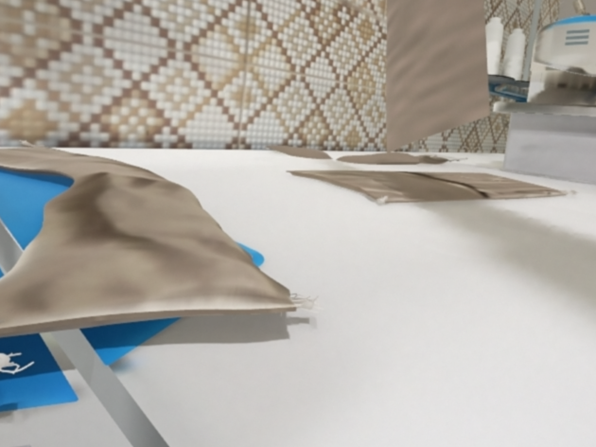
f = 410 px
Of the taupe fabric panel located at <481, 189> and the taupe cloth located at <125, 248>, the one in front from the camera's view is the taupe cloth.
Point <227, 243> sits 15 centimeters from the camera.
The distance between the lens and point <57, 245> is 15 centimeters.
